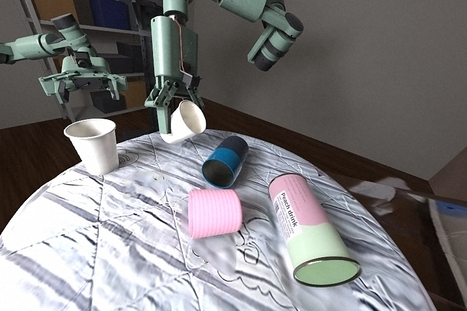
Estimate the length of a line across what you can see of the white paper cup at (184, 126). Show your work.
Actual size ≈ 9.9 cm
Edge pixels: (172, 144), (199, 107)
Size in pixels = √((199 - 172)² + (144 - 107)²) = 46 px
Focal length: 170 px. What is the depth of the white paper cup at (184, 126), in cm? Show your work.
Depth = focal length · actual size / size in pixels = 170 · 9.9 / 46 = 36.6 cm
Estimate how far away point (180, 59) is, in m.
0.314
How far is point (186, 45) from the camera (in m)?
0.320
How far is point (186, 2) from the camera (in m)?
0.305
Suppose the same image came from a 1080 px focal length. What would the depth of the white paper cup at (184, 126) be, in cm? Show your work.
Depth = focal length · actual size / size in pixels = 1080 · 9.9 / 46 = 232.4 cm
